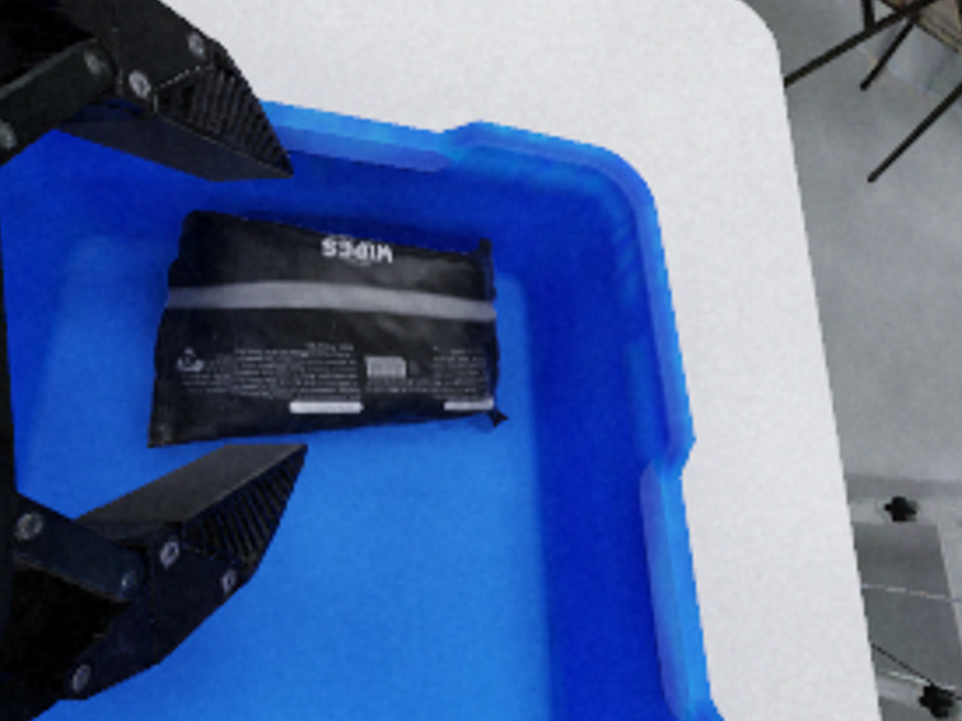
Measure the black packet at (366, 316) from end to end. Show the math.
Physical span ≈ 12.4 cm
Edges: (157, 330), (493, 309)
Span in the image = √((493 - 157)² + (330 - 309)²) = 337 px
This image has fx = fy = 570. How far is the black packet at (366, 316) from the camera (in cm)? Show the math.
Depth = focal length × physical span / span in the image = 570 × 12.4 / 337 = 21.0 cm
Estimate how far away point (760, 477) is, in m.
0.30
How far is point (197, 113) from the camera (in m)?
0.12
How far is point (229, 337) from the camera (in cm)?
20.0
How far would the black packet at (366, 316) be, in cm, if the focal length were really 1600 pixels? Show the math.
Depth = focal length × physical span / span in the image = 1600 × 12.4 / 337 = 58.9 cm
